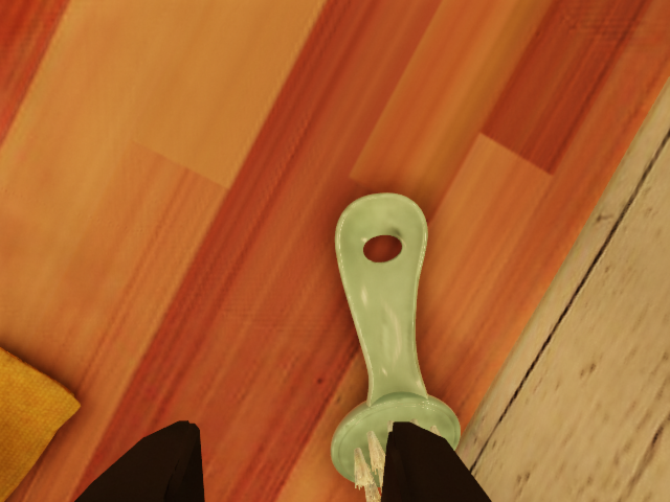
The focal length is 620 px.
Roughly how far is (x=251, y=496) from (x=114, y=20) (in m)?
0.15

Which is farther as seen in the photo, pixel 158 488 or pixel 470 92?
pixel 470 92

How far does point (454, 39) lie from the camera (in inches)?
7.20

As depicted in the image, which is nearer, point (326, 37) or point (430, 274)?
point (326, 37)

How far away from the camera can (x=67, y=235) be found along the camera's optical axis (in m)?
0.17

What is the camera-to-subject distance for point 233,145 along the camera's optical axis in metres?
0.18

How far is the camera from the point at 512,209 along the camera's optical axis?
0.647 feet

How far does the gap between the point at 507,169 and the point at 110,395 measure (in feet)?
0.46

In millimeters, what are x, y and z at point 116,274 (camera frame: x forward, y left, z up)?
(179, 63, -7)

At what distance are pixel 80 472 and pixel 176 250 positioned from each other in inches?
2.94

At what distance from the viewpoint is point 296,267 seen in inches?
7.42

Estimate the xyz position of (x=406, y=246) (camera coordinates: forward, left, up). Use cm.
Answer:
(18.9, -2.2, 0.1)

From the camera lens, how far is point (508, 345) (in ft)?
0.68

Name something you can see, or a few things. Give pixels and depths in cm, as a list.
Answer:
- brush (385, 318): 19.0 cm

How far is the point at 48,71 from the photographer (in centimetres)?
16.5

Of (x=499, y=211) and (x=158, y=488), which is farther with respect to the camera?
(x=499, y=211)

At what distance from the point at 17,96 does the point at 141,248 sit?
0.05 meters

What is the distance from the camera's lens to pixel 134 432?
190mm
